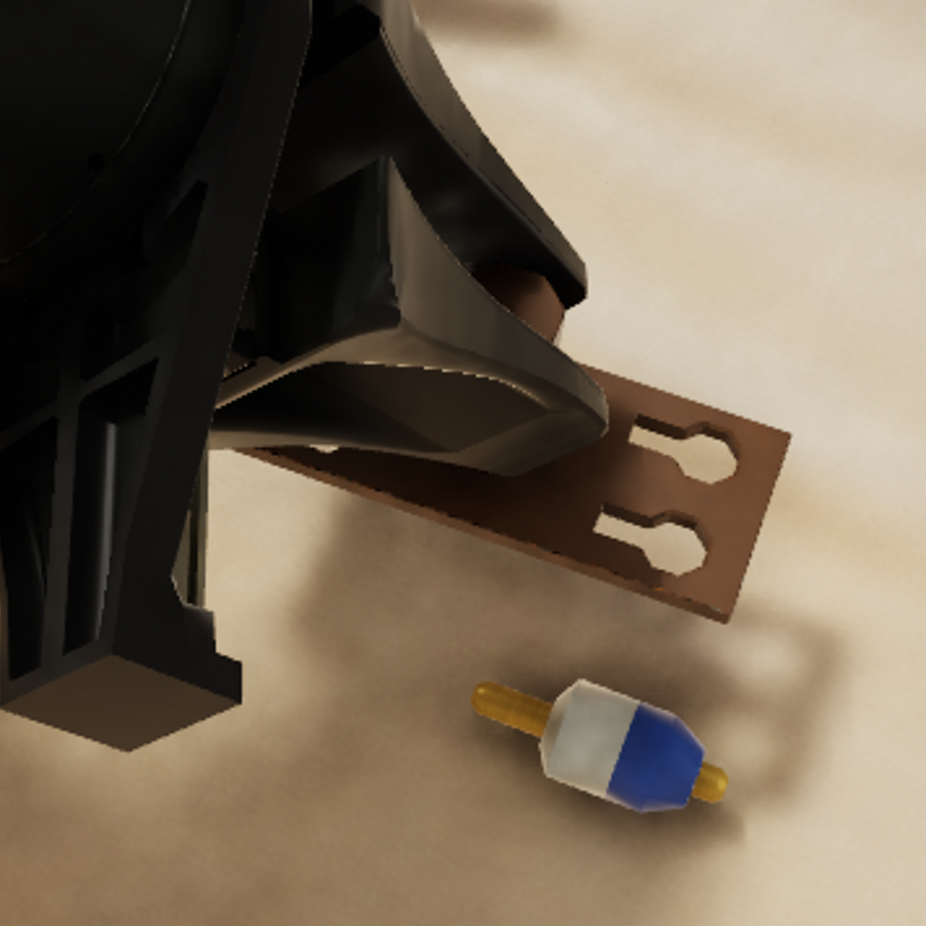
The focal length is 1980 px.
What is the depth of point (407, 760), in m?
0.340
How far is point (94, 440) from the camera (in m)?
0.229
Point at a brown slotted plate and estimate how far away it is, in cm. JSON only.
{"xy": [511, 513], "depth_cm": 31.9}
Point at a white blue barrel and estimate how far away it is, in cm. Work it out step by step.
Position in the image: (651, 771)
Edge pixels: (473, 694), (725, 788)
Span in the image = √((725 - 473)² + (788 - 694)²) = 269 px
Actual span ≈ 4.4 cm
Depth = focal length × actual span / span in the image = 1980 × 4.4 / 269 = 32.4 cm
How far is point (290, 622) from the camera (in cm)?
35.2
